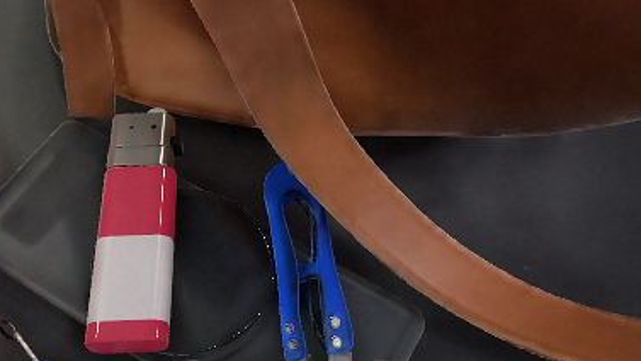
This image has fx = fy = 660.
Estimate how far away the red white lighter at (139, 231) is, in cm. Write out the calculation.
True size ≈ 2.3 cm
Edges: (98, 228), (173, 234)
Apparent size = sqrt((173 - 98)^2 + (234 - 228)^2) = 75 px
Distance = focal length * true size / apparent size = 660 * 2.3 / 75 = 20.2 cm
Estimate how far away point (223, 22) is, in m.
0.133
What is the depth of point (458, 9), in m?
0.178
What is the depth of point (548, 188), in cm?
25.2
